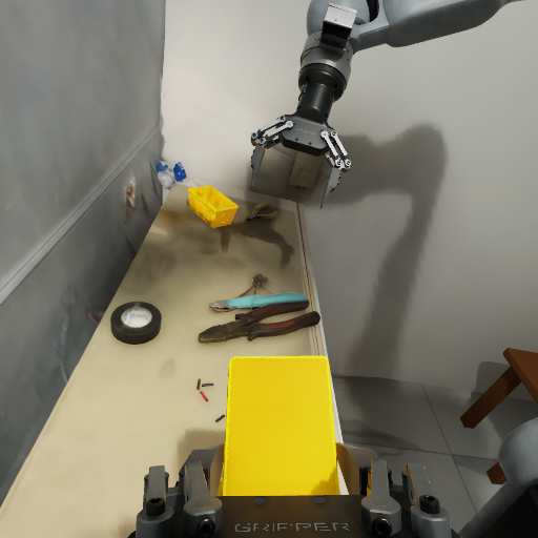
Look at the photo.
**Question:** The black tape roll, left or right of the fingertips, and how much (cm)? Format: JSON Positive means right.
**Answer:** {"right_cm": -19.9}

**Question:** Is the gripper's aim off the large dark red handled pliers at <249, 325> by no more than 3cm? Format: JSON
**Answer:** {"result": false}

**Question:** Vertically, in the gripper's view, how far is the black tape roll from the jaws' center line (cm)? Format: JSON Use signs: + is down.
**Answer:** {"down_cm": -7.1}

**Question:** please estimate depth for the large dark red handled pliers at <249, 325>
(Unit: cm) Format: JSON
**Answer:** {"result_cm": 56.0}

